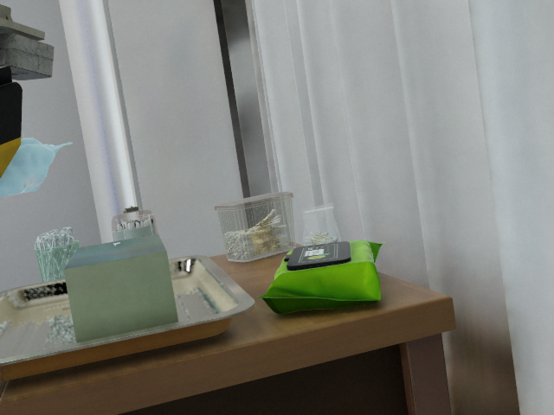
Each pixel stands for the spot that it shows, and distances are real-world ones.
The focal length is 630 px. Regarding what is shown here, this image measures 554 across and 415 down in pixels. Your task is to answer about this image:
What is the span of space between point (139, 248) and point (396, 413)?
0.279 m

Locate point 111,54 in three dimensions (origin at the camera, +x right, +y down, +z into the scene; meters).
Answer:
(-0.382, -0.352, 1.452)

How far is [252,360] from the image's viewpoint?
508 mm

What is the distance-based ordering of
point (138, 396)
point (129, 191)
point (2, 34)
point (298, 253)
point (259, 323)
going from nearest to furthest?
point (2, 34) < point (138, 396) < point (259, 323) < point (298, 253) < point (129, 191)

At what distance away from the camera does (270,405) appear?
0.540 metres

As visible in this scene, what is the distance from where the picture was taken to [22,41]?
0.445 m

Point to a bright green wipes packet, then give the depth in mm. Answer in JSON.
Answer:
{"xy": [316, 287], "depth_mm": 565}

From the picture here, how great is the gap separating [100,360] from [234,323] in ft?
0.404

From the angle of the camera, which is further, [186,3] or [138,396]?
[186,3]

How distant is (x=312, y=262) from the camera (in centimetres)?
58.3

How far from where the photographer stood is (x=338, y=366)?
0.555 metres

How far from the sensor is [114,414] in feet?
1.570

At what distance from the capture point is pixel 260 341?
51.0cm

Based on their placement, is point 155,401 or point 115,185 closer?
point 155,401

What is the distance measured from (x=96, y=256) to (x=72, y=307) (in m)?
0.062

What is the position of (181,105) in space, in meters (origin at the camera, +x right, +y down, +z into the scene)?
(-0.228, -0.243, 1.502)

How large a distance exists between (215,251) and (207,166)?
0.209 m

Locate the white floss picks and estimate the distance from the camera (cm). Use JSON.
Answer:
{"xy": [52, 243], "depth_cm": 85.0}

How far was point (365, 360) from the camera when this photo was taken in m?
0.563
